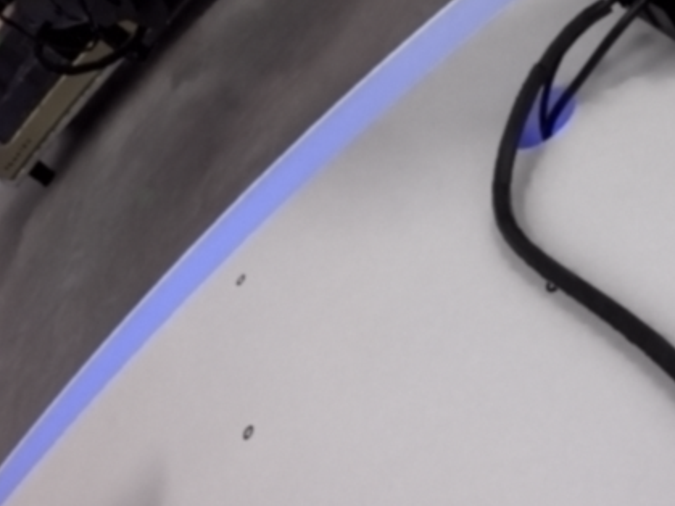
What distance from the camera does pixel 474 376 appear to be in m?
0.19

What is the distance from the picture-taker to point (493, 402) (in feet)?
0.60

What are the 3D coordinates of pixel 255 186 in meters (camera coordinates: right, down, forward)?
(-0.039, -0.031, 0.381)

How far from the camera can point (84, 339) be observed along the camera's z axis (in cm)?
43.9

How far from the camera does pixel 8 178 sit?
2.476 feet

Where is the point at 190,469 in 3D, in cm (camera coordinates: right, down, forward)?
(-5.1, 7.1, 26.6)

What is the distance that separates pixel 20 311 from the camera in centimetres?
59.2

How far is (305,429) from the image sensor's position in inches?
9.10

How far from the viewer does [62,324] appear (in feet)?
1.60

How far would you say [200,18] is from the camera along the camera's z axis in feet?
2.36

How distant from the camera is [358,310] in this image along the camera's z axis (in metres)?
0.25
